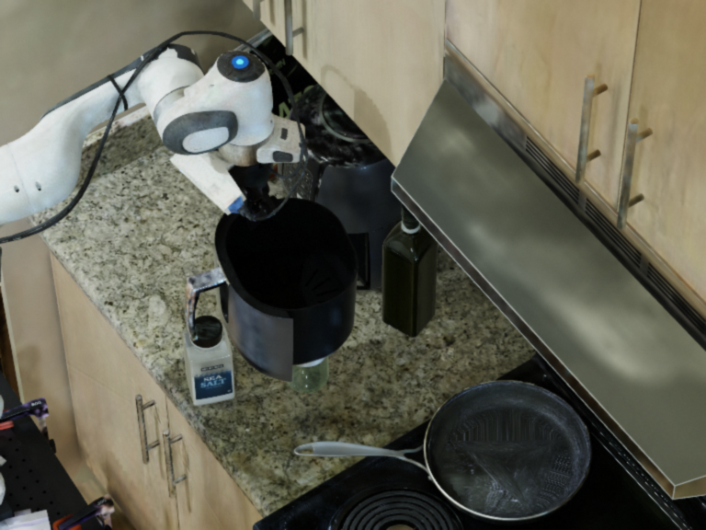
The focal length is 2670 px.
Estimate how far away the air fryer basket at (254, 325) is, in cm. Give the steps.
Physical size ≈ 26.8 cm
Edges: (243, 358), (317, 203)
Size in pixels = sqrt((317 - 243)^2 + (358 - 203)^2) = 172 px
Distance = focal length * physical size / size in pixels = 2670 * 26.8 / 172 = 416.0 cm
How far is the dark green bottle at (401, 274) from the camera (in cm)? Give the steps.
Physical size ≈ 9.4 cm
Edges: (382, 274), (436, 275)
Size in pixels = sqrt((436 - 382)^2 + (275 - 274)^2) = 54 px
Distance = focal length * physical size / size in pixels = 2670 * 9.4 / 54 = 464.8 cm
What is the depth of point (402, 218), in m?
4.42
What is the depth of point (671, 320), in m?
3.50
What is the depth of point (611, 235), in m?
3.54
